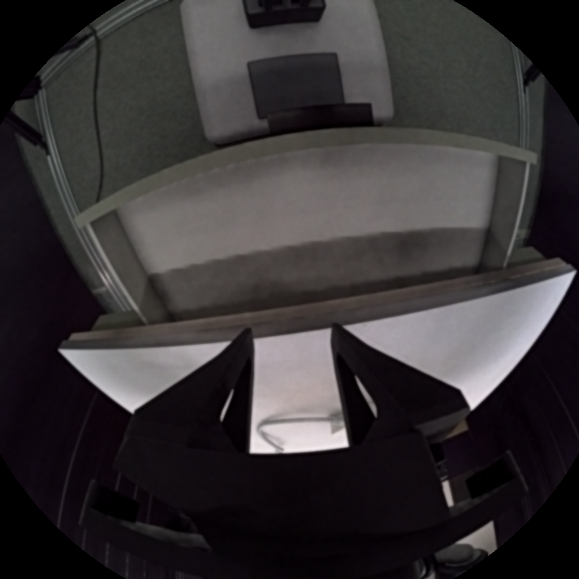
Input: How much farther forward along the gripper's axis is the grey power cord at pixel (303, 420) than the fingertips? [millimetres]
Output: 55
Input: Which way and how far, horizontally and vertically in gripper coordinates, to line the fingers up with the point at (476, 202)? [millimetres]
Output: 220 right / 73 up
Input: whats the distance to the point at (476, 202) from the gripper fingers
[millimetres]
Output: 259
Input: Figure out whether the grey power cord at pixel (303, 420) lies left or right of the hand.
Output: right
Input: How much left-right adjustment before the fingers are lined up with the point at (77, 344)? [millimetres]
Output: 283 left
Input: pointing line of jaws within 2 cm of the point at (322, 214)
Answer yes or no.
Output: no
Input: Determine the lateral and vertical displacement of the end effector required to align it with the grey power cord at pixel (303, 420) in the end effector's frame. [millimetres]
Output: 19 right / 202 down
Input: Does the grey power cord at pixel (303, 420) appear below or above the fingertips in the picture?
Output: below
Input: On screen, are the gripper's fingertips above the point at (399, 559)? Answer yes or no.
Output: yes
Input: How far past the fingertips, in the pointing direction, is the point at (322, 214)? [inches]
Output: 4.8
